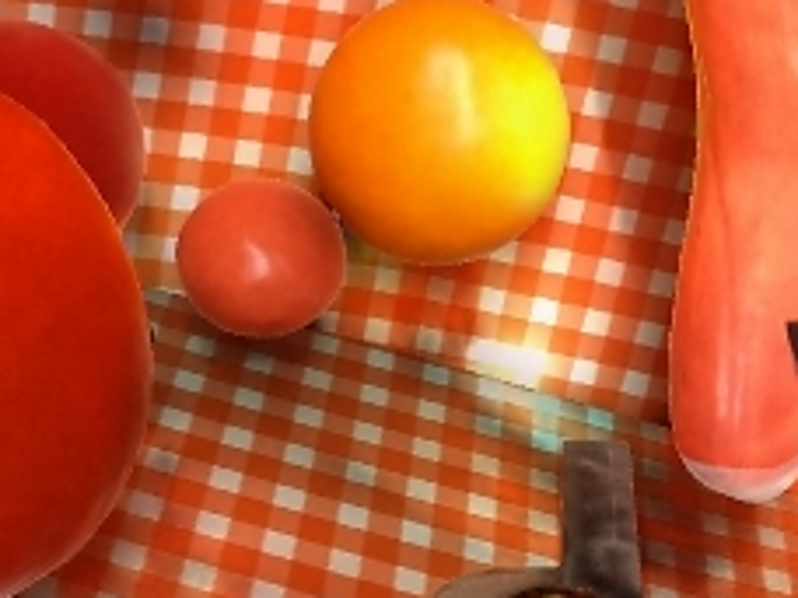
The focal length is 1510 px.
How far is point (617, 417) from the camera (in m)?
0.30
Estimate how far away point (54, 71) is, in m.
0.24
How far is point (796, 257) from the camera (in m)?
0.24
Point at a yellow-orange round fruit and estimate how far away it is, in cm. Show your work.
Pixel: (481, 152)
Opposite edges: (308, 129), (570, 129)
Size in the image = 570 − 308 = 262 px
Physical size ≈ 4.5 cm
Depth = focal length × physical size / size in the image = 1510 × 4.5 / 262 = 25.9 cm
